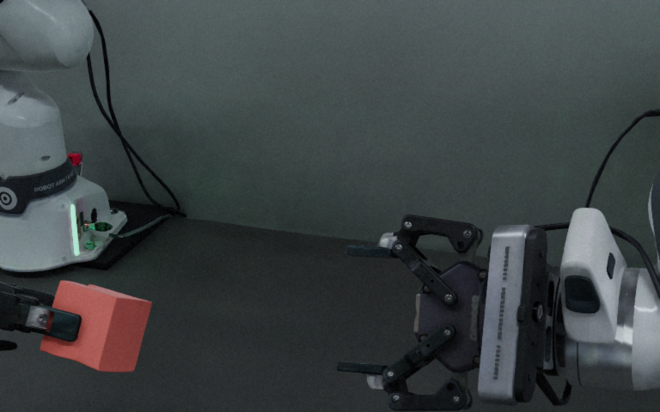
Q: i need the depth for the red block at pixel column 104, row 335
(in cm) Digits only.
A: 85
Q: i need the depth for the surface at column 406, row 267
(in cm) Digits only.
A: 152
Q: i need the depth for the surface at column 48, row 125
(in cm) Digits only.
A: 149
